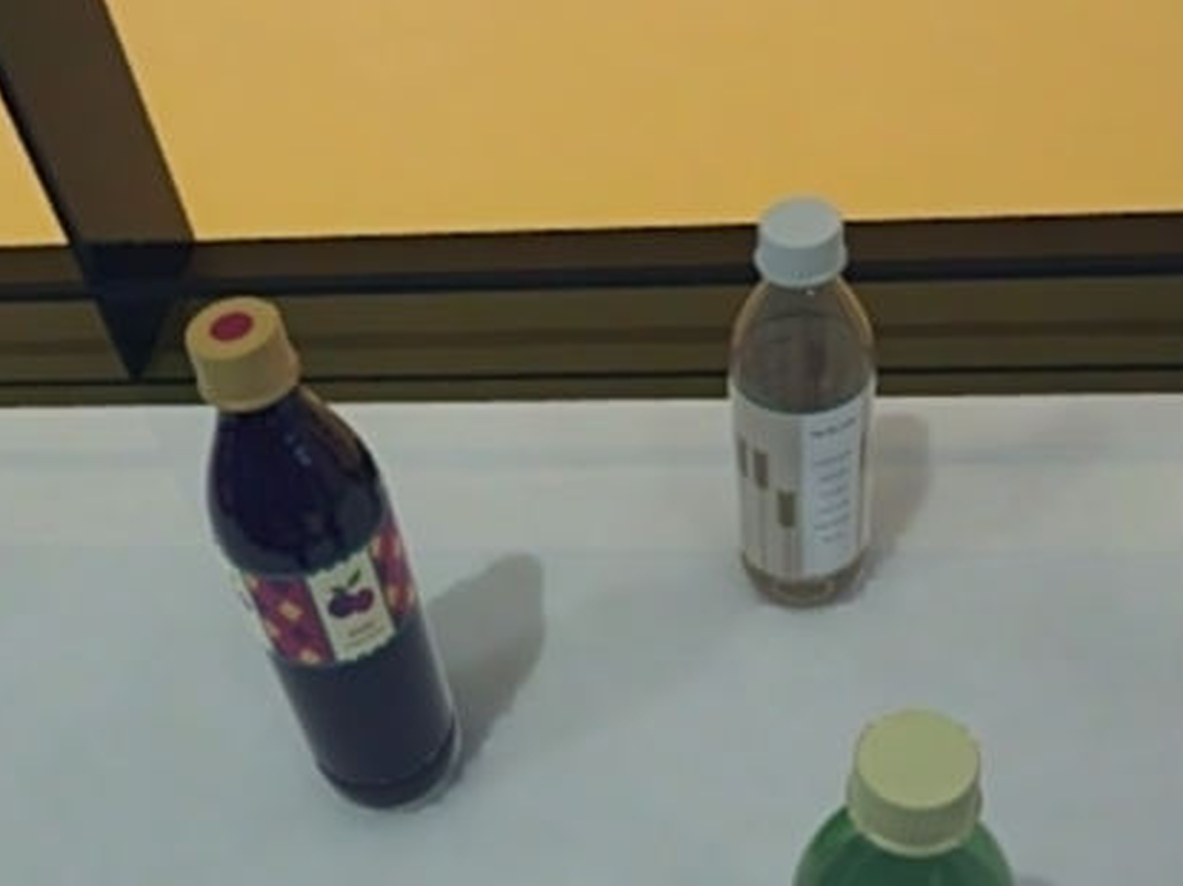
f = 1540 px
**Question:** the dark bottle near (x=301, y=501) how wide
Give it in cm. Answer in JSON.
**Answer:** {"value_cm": 6.0}

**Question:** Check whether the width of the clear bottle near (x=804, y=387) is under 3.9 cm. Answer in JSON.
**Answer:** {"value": false}

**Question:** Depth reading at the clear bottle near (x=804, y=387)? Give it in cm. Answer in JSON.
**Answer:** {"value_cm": 57.4}

